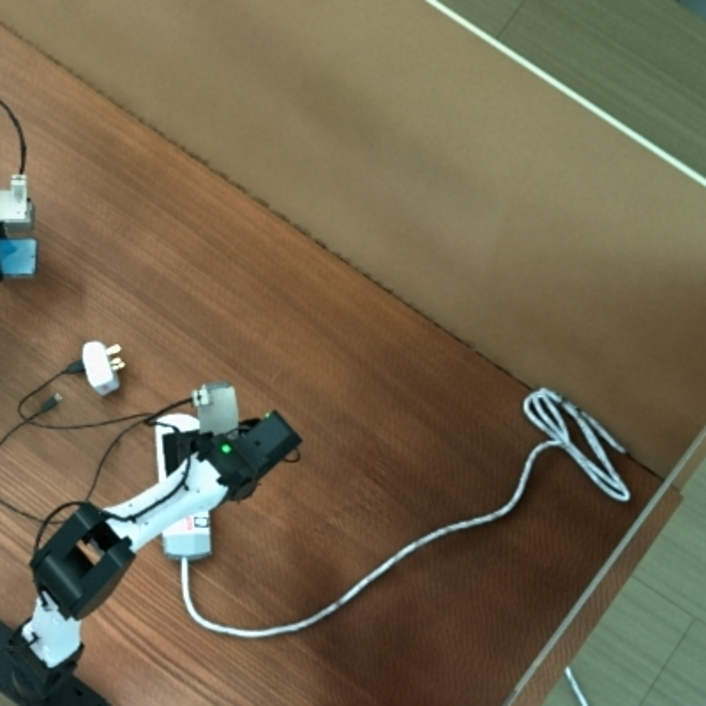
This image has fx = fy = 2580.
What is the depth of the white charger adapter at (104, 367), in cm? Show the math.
Real span ≈ 7.0 cm
Opposite edges: (97, 342), (111, 389)
Span in the image = √((111 - 97)² + (389 - 342)²) = 49 px
Distance = focal length × real span / span in the image = 2580 × 7.0 / 49 = 368.6 cm
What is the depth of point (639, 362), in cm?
349.5
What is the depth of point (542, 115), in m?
3.122
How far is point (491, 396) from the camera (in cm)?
374.0
